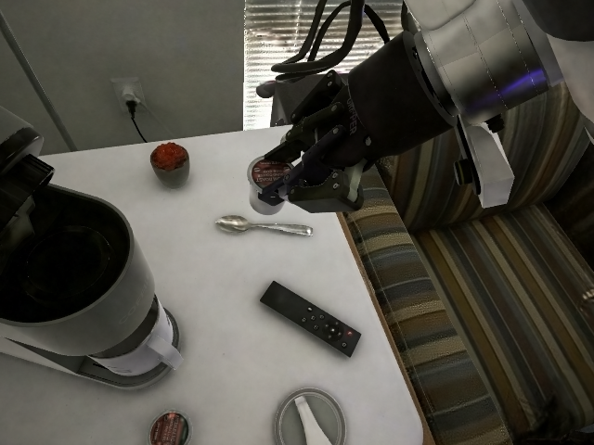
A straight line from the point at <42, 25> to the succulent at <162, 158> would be 54.2 cm long.
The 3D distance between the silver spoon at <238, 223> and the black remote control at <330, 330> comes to 22.9 cm.
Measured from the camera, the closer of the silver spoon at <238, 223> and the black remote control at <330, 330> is the black remote control.
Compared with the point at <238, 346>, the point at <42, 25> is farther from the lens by 31.3 cm.
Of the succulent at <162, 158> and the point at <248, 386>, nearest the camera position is the point at <248, 386>.
